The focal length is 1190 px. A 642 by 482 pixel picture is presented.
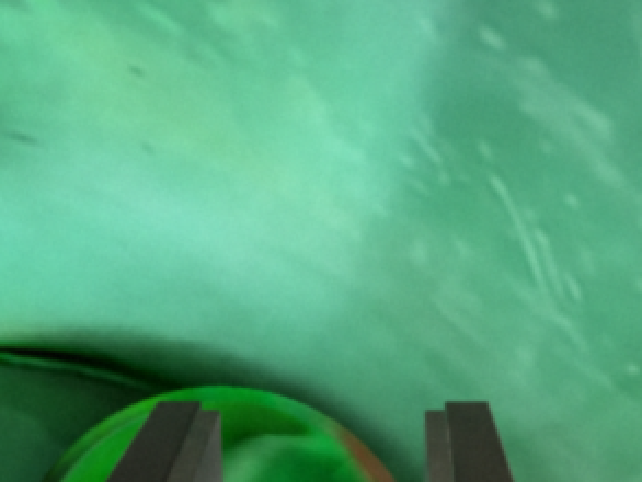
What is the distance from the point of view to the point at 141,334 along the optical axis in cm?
31.4

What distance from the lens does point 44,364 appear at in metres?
0.322

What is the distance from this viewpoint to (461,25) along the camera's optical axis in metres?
0.191

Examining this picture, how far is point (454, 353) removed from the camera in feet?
0.844

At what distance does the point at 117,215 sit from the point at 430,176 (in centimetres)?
8.2

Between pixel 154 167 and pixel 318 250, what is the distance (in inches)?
1.52

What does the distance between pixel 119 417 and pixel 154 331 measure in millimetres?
28

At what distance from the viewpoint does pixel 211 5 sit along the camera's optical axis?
208 mm

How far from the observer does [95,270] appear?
0.954 ft

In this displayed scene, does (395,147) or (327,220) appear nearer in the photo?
(395,147)

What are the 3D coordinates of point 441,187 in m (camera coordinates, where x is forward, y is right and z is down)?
(0.222, 0.022, -0.010)

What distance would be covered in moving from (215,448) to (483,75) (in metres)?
0.075

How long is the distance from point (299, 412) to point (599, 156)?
12.7 centimetres

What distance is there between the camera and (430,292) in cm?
24.7

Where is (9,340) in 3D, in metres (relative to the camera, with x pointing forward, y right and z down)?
(0.320, -0.082, 0.026)

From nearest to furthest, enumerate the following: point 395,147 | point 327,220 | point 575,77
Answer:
point 575,77, point 395,147, point 327,220

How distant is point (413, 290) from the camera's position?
0.250 meters

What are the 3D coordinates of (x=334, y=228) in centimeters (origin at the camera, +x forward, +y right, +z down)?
(24.8, 0.3, -0.2)

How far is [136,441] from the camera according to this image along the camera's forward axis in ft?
0.538

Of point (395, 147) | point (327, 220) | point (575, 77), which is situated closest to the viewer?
point (575, 77)

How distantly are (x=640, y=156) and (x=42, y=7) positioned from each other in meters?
0.108
